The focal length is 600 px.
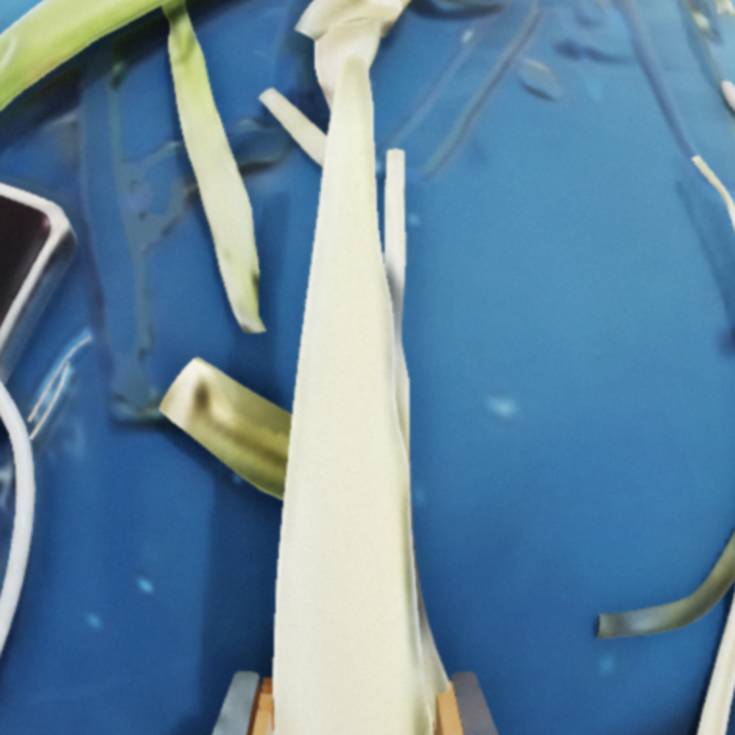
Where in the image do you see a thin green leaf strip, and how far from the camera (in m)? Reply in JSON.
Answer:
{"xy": [214, 161], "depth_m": 0.137}

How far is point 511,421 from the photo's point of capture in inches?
5.03

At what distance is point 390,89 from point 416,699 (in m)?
0.15

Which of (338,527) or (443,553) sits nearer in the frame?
(338,527)

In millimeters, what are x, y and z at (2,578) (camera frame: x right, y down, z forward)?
(-84, 48, 114)

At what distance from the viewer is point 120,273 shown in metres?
0.14

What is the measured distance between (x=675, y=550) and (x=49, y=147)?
19.5cm

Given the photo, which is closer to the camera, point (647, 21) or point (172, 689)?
point (172, 689)

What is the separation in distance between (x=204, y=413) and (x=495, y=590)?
71 millimetres

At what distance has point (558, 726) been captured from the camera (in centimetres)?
10.9

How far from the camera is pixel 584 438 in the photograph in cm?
12.7

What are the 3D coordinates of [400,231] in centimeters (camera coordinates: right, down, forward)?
(0.7, -2.9, 12.3)

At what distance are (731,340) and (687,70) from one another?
0.316ft

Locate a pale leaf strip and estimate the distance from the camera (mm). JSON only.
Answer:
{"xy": [727, 675], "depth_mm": 110}

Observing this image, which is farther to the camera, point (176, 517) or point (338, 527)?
point (176, 517)

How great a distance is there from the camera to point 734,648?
111mm

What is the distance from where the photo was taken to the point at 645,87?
15.8cm

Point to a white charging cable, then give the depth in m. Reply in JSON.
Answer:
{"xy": [22, 472], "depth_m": 0.111}

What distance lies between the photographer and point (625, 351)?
13.3cm

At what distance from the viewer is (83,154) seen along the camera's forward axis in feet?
0.48
